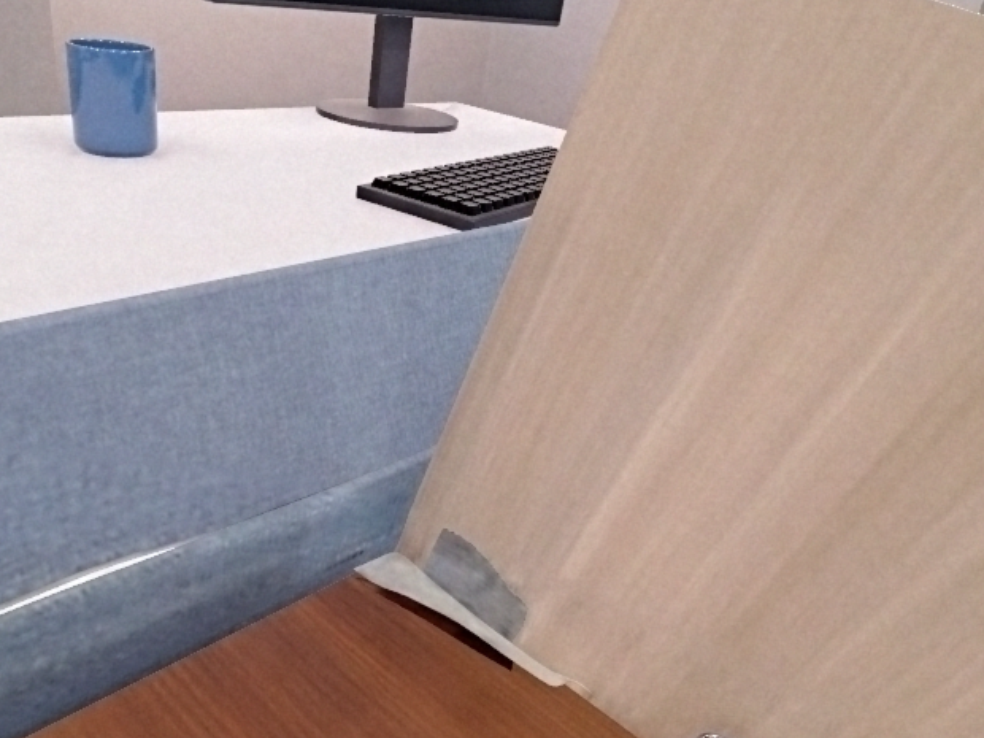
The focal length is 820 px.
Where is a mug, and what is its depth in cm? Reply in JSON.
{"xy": [94, 75], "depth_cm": 74.8}
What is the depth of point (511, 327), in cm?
25.9
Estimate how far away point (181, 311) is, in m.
0.29
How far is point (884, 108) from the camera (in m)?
0.17
